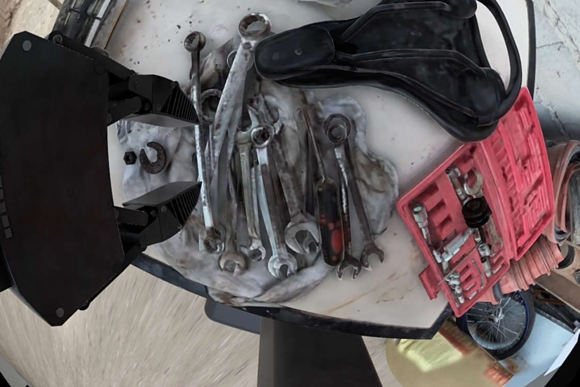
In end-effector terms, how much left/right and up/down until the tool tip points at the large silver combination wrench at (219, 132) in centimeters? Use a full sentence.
The sideways and vertical offset from the gripper's axis to the large silver combination wrench at (219, 132) is 1.8 centimeters to the right and 1.6 centimeters up.
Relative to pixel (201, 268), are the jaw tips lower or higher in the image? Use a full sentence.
The jaw tips are higher in the image.
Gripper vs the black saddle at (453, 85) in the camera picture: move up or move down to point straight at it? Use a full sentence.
Pointing the TCP at the black saddle means moving it in the image up.
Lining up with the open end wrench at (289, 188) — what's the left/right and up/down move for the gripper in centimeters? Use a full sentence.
Before approaching the open end wrench at (289, 188), the arm must first move 7.7 centimeters to the right and 3.5 centimeters down.
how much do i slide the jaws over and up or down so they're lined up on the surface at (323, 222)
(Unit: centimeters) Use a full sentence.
The sideways and vertical offset from the gripper's axis to the surface at (323, 222) is 10.9 centimeters to the right and 6.4 centimeters down.
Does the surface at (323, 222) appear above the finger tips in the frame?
No.
